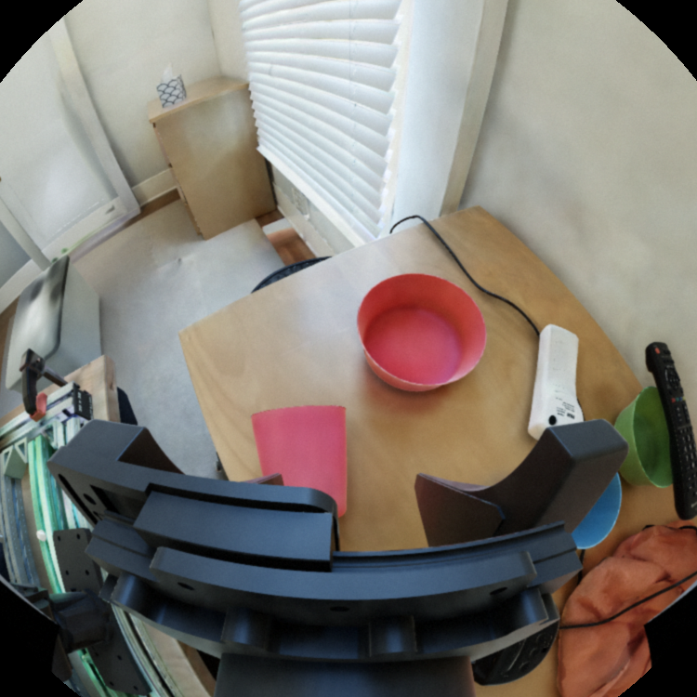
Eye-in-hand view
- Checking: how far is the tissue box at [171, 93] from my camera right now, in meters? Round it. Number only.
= 0.83
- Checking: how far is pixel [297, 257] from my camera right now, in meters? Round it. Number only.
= 1.40
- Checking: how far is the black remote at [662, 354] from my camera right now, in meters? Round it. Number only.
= 0.22
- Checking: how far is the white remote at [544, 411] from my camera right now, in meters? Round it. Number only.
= 0.23
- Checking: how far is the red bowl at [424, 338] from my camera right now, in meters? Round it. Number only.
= 0.31
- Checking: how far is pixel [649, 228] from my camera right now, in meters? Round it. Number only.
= 0.21
